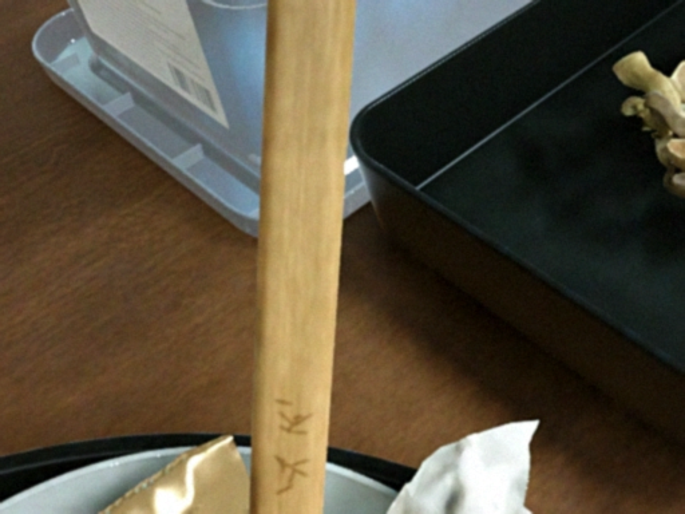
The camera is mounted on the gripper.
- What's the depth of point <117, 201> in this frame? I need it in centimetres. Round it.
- approx. 32 centimeters
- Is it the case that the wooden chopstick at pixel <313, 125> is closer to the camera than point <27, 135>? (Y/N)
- Y
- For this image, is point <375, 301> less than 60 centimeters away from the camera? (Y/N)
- Y
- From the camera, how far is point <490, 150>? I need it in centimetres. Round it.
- approx. 32 centimeters
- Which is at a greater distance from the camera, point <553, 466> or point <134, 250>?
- point <134, 250>
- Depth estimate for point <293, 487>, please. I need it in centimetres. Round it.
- approx. 7 centimeters
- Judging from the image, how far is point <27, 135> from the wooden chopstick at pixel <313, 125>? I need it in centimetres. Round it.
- approx. 31 centimeters
